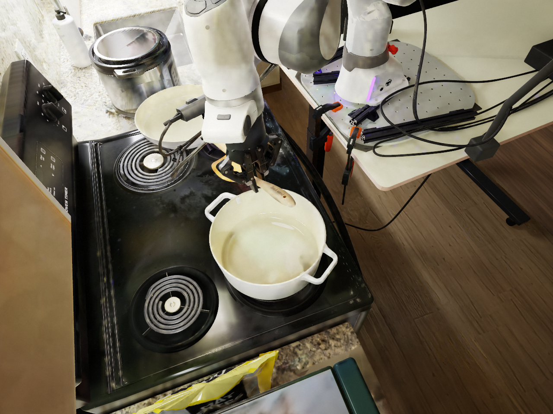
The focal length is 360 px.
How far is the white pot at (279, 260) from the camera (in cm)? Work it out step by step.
Real size ≈ 24.9 cm
Edge pixels: (215, 260), (322, 219)
Size in pixels = √((322 − 215)² + (260 − 219)²) = 115 px
Depth = focal length × real size / size in pixels = 360 × 24.9 / 115 = 77.9 cm
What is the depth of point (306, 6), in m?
0.464
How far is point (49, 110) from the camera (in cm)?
84.2
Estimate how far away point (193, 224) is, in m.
0.917
